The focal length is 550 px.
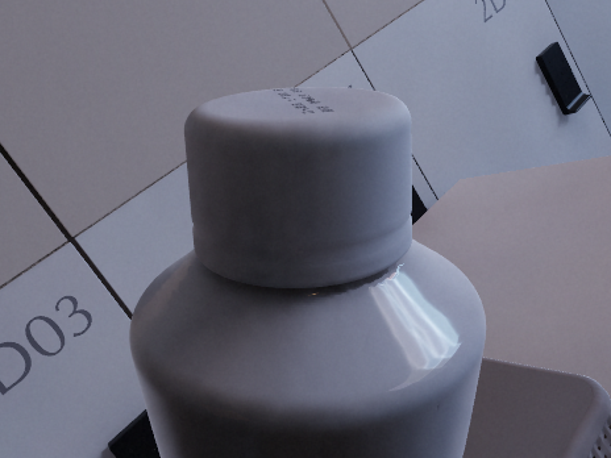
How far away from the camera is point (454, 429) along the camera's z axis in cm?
9.2

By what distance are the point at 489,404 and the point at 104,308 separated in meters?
0.35

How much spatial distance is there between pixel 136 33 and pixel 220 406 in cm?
50.7

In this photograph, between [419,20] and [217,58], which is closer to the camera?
[217,58]

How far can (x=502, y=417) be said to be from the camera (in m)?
0.25

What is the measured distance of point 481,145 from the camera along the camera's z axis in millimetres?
746

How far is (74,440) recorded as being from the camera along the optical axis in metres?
0.48

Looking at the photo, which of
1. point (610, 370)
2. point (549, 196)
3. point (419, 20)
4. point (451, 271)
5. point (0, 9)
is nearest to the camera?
point (451, 271)

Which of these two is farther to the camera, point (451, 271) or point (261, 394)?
point (451, 271)

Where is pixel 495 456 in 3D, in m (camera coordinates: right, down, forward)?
(0.079, 0.094, 0.233)

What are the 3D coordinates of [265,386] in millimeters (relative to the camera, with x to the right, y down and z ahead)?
(-6, 22, 79)

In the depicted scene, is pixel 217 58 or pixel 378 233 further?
pixel 217 58

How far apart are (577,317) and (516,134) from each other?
47.4cm

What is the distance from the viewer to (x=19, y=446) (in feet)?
1.50

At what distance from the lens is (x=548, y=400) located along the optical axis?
0.24m

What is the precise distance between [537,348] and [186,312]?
0.33m

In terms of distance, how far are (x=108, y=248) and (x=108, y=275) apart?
2.5cm

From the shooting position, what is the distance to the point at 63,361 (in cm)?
47.4

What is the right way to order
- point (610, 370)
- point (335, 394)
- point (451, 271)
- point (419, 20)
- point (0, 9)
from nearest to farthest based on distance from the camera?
point (335, 394), point (451, 271), point (610, 370), point (0, 9), point (419, 20)

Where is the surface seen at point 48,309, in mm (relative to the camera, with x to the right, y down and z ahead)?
(-221, 69, 469)

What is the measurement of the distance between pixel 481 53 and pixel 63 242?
1.952ft

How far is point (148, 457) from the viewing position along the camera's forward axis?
498mm

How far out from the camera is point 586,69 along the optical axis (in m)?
0.88
